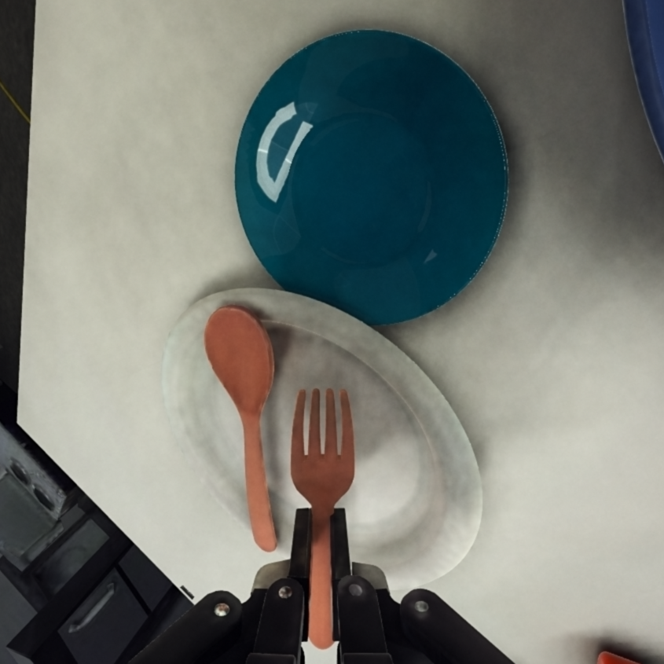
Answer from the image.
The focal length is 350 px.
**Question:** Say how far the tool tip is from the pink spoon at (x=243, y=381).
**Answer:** It measures 7.2 centimeters.

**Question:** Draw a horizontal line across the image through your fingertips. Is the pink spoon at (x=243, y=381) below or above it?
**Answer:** In the image, the pink spoon at (x=243, y=381) is above the fingertips.

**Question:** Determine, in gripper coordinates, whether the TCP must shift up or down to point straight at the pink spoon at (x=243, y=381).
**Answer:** Shift up.

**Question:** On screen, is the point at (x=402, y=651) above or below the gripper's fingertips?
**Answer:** The point at (x=402, y=651) appears below the gripper's fingertips in the picture.

